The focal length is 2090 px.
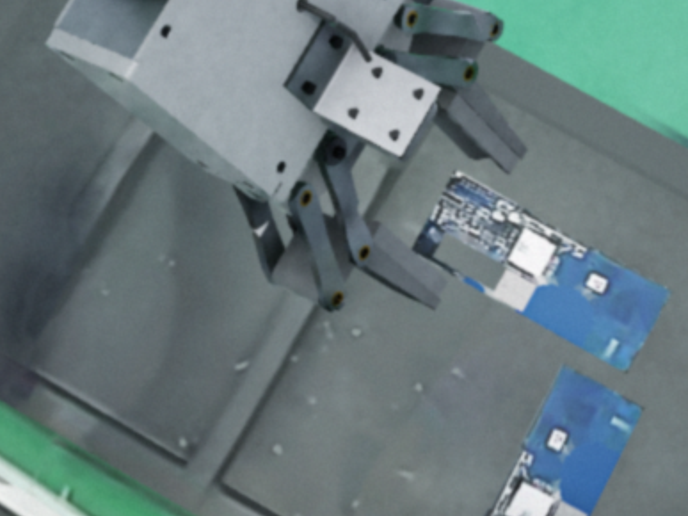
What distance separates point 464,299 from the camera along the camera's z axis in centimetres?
82.7

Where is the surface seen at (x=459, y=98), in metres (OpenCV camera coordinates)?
(0.043, -0.059, 0.776)

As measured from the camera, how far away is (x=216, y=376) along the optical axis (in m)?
0.827

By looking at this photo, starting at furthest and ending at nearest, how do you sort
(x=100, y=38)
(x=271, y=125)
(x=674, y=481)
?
(x=674, y=481)
(x=271, y=125)
(x=100, y=38)

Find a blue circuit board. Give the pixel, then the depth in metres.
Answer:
(576, 419), 0.809 metres

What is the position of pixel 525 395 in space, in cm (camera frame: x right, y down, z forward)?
(7.1, 5.4, 81.9)

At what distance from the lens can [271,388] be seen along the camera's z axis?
82.4cm

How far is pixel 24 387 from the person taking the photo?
0.821 meters

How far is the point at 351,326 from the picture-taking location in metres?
0.828

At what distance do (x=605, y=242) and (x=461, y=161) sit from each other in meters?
0.066

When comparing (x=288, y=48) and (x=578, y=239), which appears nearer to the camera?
(x=288, y=48)

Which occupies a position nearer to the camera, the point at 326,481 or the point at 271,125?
the point at 271,125

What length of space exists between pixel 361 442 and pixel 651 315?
12.3 cm

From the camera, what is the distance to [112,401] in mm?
828

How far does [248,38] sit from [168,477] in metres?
0.214

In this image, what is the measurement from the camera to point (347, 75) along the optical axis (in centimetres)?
70.1

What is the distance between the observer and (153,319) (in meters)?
0.833

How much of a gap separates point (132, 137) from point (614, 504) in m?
0.241
